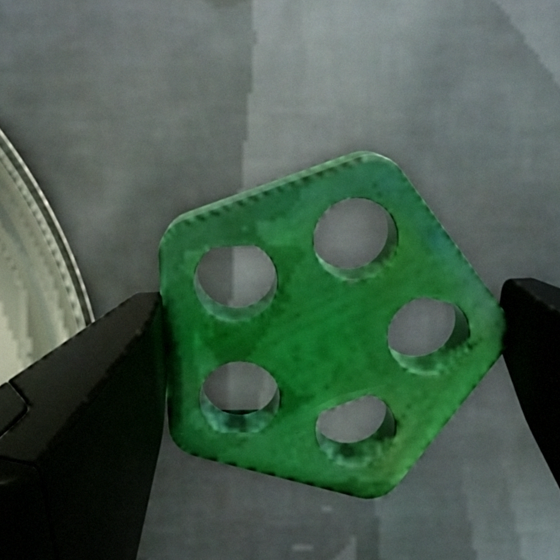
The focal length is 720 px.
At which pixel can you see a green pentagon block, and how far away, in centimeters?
(286, 329), 10.7 centimeters

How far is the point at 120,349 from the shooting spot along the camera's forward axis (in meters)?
0.083

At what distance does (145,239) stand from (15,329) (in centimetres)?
3.3

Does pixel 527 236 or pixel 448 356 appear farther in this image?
pixel 527 236

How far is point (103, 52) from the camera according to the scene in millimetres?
145

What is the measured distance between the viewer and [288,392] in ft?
0.358

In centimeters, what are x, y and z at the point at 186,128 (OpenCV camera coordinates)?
(-1.9, -3.2, 15.0)

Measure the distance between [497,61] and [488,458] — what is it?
90mm

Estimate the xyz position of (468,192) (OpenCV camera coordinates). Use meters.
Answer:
(0.040, -0.019, 0.156)

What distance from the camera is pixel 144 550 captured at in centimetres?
17.5

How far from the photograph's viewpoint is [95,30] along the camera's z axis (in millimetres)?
144

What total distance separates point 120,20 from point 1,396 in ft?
0.317

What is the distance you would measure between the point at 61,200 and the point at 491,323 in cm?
9.3

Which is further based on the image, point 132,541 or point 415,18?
point 415,18

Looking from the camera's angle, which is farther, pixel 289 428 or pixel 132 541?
pixel 289 428

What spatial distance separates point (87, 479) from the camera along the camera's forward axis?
0.230 ft

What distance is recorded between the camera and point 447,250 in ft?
0.344

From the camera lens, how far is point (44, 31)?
5.65 inches
